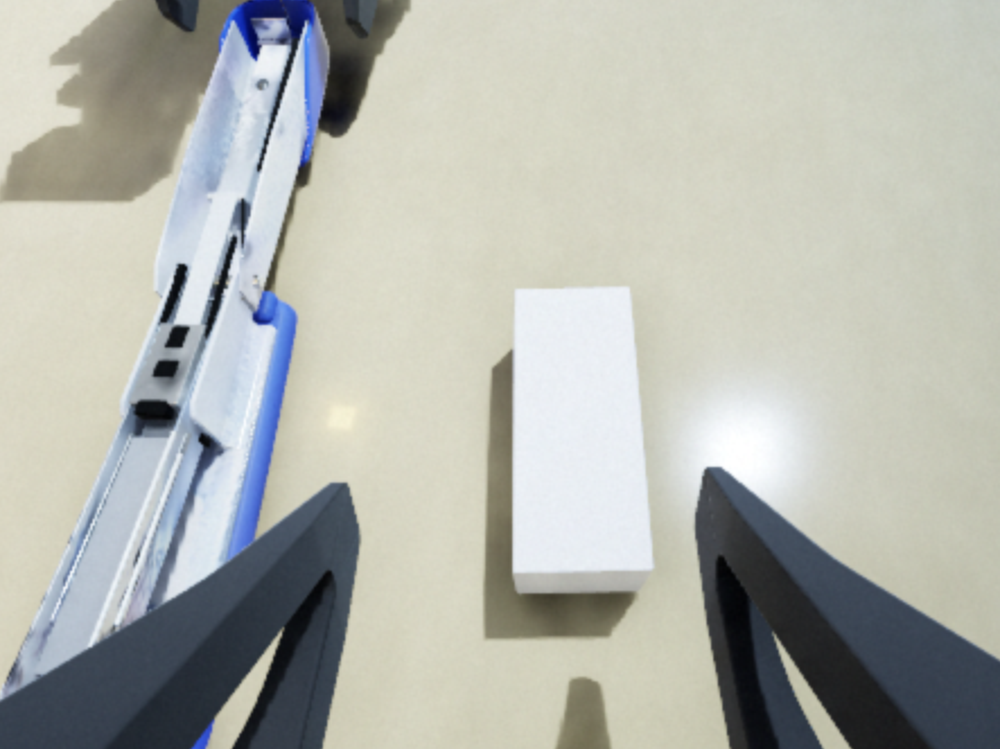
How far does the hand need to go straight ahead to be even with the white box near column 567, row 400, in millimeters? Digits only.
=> 47
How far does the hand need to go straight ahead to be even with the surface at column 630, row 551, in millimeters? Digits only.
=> 14
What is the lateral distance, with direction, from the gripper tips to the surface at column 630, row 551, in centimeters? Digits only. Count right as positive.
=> 2.2
